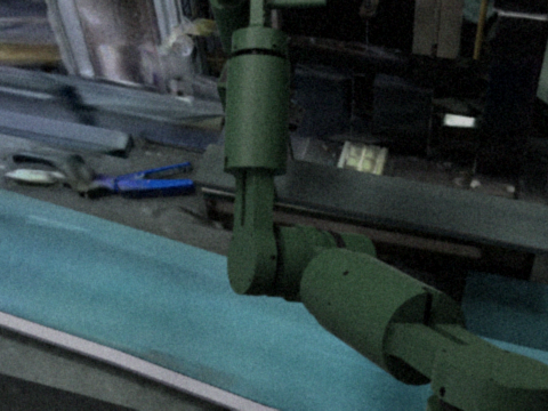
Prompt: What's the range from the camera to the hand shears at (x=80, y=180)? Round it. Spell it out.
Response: One hundred forty-five centimetres

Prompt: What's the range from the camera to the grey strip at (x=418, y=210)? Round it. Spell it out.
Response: One hundred twenty-three centimetres

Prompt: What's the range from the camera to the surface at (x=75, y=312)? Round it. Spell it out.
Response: One hundred twenty-nine centimetres

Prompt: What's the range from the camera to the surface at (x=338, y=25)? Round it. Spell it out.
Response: One hundred thirty-eight centimetres

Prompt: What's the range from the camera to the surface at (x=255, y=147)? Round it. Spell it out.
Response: Ninety-four centimetres

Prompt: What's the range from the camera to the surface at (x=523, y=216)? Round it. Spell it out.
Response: One hundred twenty-one centimetres

